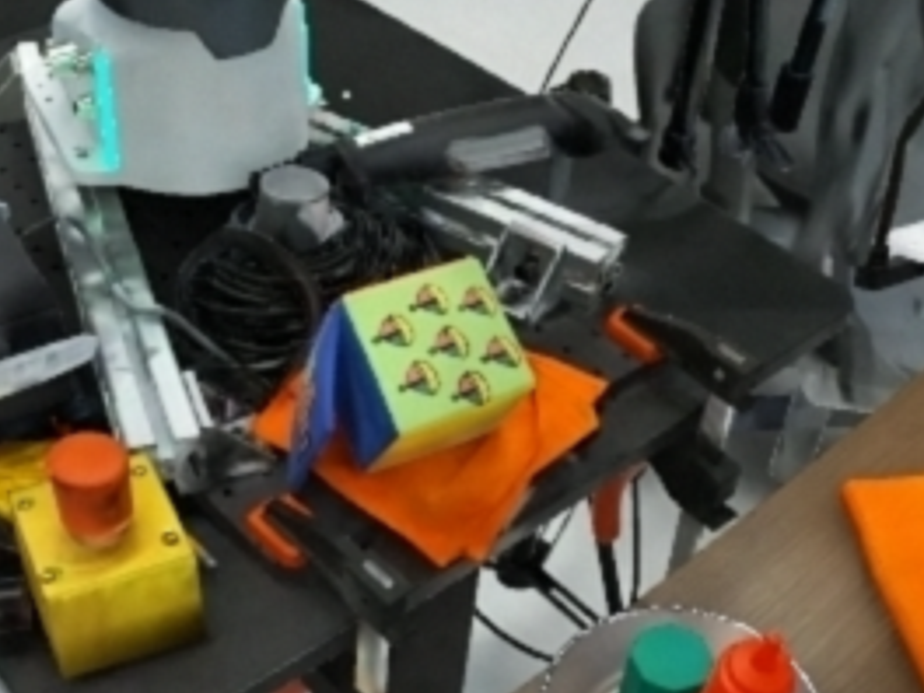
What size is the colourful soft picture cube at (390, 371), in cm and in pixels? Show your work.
Real span ≈ 11.4 cm
Opposite edges: (294, 404), (510, 332)
Apparent span = √((510 − 294)² + (404 − 332)²) = 228 px
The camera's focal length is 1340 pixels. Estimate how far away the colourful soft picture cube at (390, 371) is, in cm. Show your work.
Distance = focal length × real span / apparent span = 1340 × 11.4 / 228 = 67.0 cm
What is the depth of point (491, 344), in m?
0.65
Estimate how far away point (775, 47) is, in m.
1.09
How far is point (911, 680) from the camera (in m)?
0.64
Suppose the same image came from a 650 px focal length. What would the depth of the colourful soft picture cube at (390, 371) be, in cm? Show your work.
Distance = focal length × real span / apparent span = 650 × 11.4 / 228 = 32.5 cm
